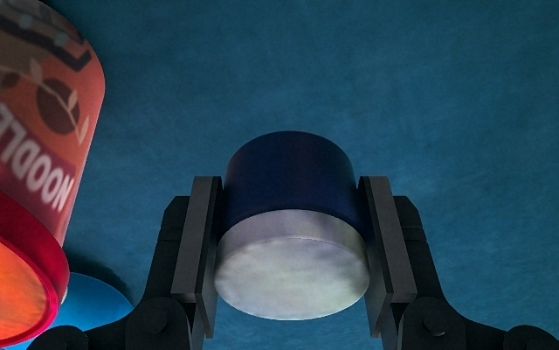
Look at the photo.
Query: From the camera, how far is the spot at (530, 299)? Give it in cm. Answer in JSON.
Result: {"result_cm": 39.3}
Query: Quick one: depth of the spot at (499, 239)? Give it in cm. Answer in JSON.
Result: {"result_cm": 32.9}
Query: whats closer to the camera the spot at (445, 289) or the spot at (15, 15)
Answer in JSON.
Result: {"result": "spot at (15, 15)"}
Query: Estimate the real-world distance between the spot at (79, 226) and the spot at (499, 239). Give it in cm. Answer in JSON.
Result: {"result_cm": 31.1}
